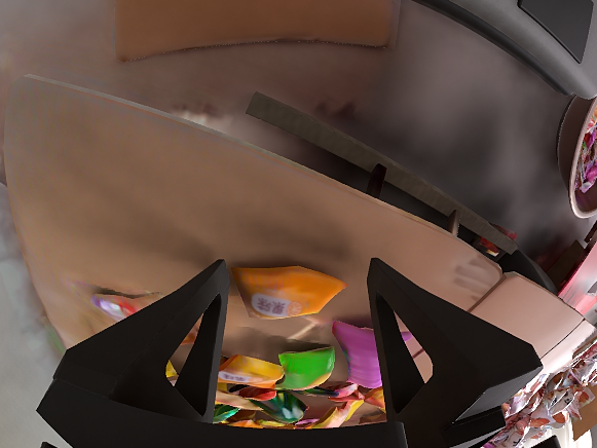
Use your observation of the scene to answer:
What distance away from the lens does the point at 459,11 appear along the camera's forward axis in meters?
0.304

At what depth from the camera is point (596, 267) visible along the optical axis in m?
0.639

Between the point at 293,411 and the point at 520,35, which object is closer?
the point at 293,411

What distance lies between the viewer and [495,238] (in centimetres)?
70.9

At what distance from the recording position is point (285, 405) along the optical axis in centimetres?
18.7

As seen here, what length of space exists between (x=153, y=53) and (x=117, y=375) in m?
0.617

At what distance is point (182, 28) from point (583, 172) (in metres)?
1.083

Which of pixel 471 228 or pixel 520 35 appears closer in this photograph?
pixel 520 35

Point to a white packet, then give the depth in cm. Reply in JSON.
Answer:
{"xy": [545, 399], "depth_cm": 27.5}

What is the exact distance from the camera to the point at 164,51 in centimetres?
43.7

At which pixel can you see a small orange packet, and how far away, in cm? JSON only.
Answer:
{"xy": [283, 299], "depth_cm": 12.1}

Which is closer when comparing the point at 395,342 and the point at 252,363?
the point at 395,342

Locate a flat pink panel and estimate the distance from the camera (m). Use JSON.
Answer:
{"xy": [587, 271], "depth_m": 0.625}

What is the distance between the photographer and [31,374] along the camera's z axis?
321 mm

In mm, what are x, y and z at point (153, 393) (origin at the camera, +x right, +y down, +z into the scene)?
(-33, 39, 48)

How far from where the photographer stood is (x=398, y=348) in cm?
9.0

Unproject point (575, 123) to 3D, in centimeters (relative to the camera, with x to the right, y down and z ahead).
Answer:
(73.1, -25.5, 41.1)

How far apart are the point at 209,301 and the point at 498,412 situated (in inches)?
3.78

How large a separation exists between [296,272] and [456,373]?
0.259ft

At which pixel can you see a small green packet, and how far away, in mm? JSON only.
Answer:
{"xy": [293, 363], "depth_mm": 149}

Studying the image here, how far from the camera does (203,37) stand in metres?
0.428
